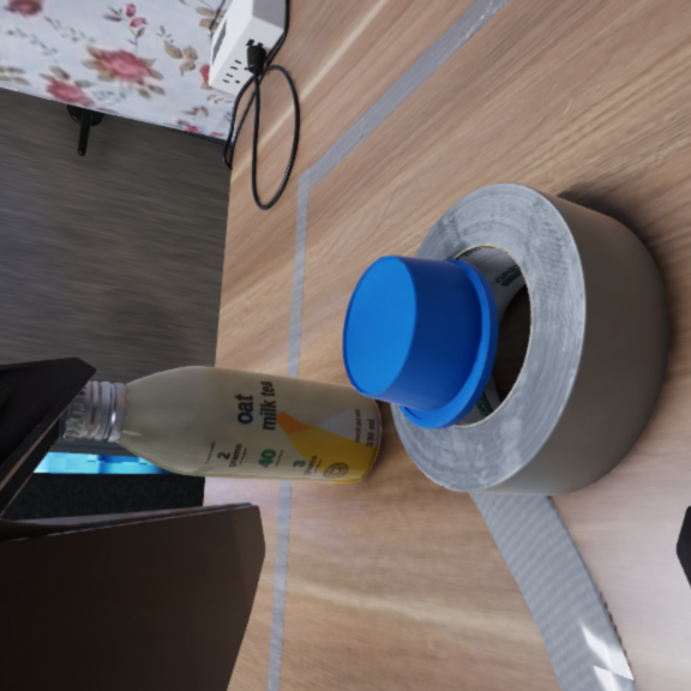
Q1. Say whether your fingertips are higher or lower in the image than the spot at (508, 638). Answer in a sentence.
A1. In the image, the fingertips appear higher than the spot at (508, 638).

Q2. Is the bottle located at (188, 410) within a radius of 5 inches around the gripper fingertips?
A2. no

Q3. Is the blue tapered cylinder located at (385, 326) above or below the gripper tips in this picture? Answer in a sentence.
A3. In the picture, the blue tapered cylinder located at (385, 326) is above the gripper tips.

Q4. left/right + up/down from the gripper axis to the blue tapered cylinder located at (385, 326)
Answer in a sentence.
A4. The in-plane displacement from the gripper axis to the blue tapered cylinder located at (385, 326) amounts to 0.9 inches to the left and 2.0 inches down.

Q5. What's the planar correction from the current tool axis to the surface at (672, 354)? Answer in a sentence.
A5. In the gripper's own frame, pointing the fingers straight at the surface at (672, 354) calls for a shift of 3.6 inches to the right and 1.9 inches down.

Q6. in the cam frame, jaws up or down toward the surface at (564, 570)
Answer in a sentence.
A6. Go down.

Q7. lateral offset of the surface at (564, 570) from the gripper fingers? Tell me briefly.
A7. Estimate: 2.1 inches to the right.

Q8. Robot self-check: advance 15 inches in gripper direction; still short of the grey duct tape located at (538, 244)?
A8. no

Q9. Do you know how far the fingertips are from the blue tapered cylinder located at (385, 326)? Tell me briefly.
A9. Estimated at 6.8 inches.

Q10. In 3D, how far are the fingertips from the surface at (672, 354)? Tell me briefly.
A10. 6.7 inches away.

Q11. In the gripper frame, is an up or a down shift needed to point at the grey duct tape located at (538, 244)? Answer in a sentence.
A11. To aim directly at the grey duct tape located at (538, 244), the end effector must shift, in its own frame, down.

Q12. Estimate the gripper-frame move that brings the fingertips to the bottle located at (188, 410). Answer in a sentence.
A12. It's 5.3 inches to the left, 5.1 inches down and 8.3 inches forward in the gripper's frame.

